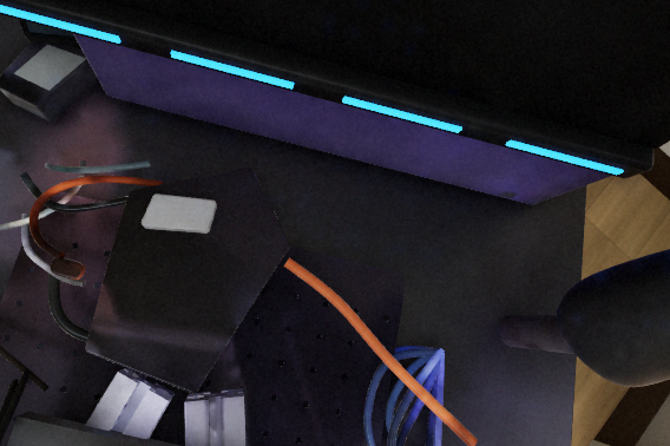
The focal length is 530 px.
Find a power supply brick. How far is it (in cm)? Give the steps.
Position in the image: (45, 72)
Edges: (20, 107), (79, 48)
Size in pixels = √((79 - 20)² + (107 - 48)²) = 83 px
True size ≈ 7.0 cm
Depth = focal length × true size / size in pixels = 530 × 7.0 / 83 = 44.7 cm
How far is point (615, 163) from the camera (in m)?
0.345
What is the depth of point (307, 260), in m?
0.430
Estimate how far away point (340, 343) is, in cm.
41.5
